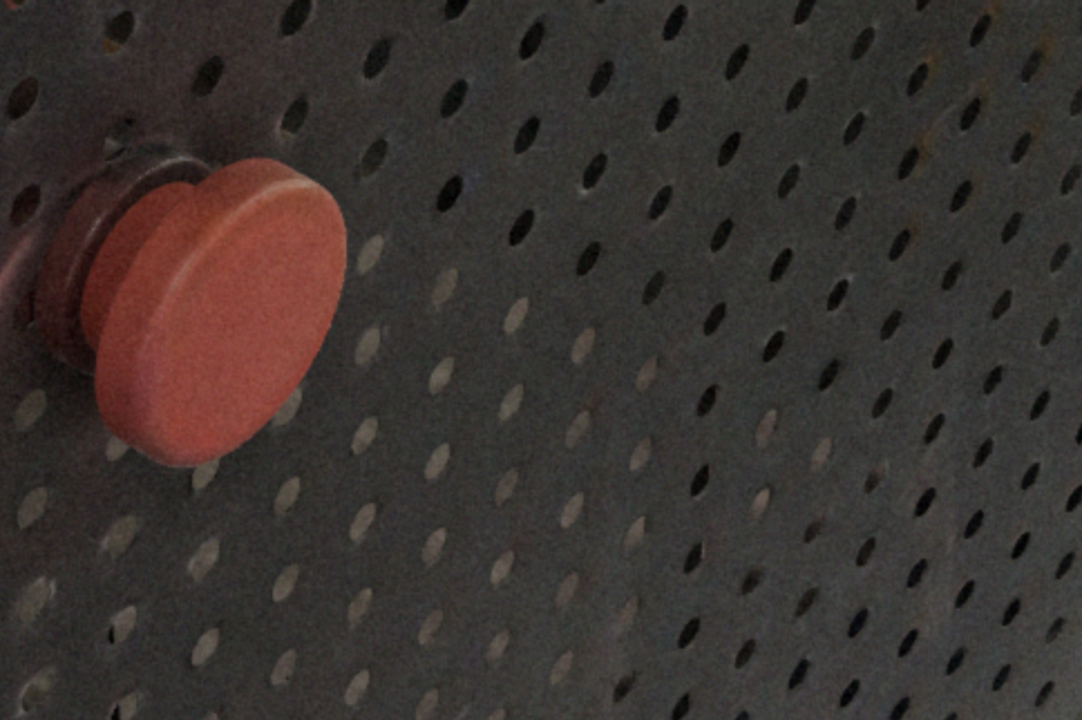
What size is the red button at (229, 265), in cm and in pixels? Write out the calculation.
Real span ≈ 3.8 cm
Endpoints: (123, 442), (288, 167)
Span in pixels = √((288 − 123)² + (442 − 167)²) = 321 px
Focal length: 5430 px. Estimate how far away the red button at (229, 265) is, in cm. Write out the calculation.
Depth = focal length × real span / span in pixels = 5430 × 3.8 / 321 = 64.3 cm
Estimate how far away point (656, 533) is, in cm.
80.8
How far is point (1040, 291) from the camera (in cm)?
88.0
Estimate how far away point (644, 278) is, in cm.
76.7
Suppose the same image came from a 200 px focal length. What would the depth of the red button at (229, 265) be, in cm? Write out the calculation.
Depth = focal length × real span / span in pixels = 200 × 3.8 / 321 = 2.4 cm
